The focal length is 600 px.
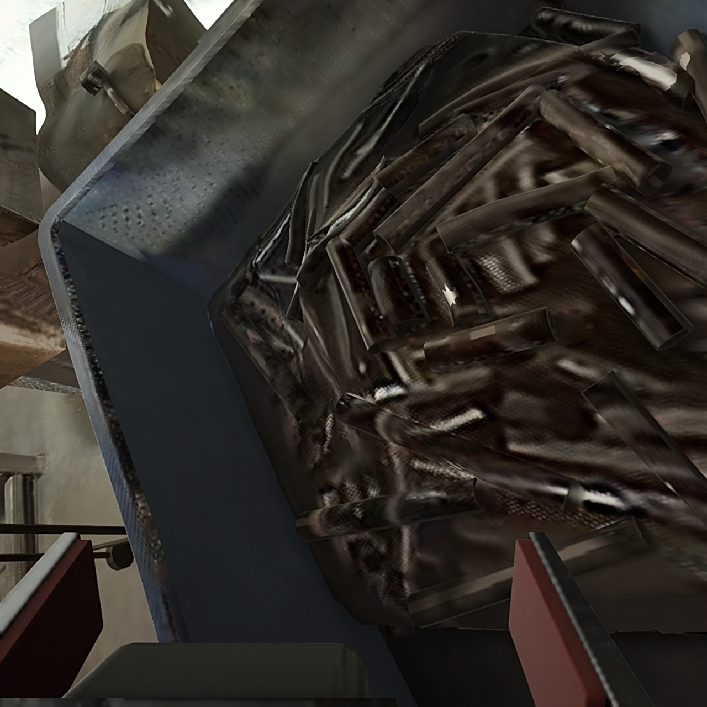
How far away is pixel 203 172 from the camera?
1.175 feet

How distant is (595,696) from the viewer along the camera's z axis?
0.299 feet

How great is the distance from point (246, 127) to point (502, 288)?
0.184 m

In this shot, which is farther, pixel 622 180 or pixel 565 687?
pixel 622 180

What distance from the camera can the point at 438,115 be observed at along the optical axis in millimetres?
320

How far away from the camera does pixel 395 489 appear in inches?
11.16

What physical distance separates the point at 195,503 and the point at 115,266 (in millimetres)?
167

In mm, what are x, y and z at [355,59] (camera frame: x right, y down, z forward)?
(1, -170, 349)

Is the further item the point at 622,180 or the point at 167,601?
the point at 622,180

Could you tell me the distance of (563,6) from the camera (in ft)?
1.217

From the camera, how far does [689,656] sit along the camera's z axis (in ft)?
0.853

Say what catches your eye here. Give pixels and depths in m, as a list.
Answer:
- dark metal tube (644, 427): 0.228 m
- metal pipe (673, 328): 0.221 m

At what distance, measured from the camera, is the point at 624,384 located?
0.774 feet

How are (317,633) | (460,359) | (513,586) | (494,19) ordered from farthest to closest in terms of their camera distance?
(494,19)
(317,633)
(460,359)
(513,586)

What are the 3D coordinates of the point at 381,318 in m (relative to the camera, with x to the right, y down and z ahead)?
(0.013, -0.016, 0.277)

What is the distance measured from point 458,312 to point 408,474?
78 mm

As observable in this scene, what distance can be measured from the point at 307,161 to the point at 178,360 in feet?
0.493

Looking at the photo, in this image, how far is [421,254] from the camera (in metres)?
0.284
